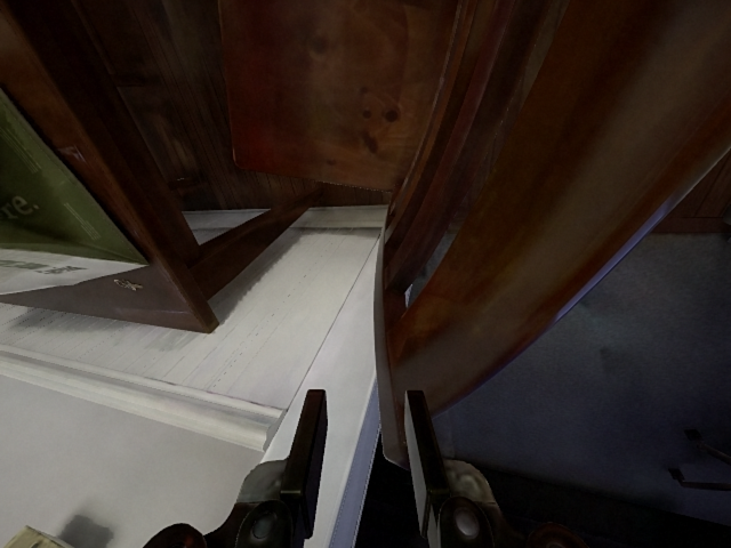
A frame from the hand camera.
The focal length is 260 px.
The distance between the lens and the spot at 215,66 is 0.969 metres.
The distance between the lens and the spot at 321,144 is 0.587 metres.
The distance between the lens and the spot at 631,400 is 1.290 metres.
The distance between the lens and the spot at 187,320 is 0.553 metres.
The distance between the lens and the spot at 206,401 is 0.420 metres.
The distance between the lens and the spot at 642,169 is 0.083 metres.
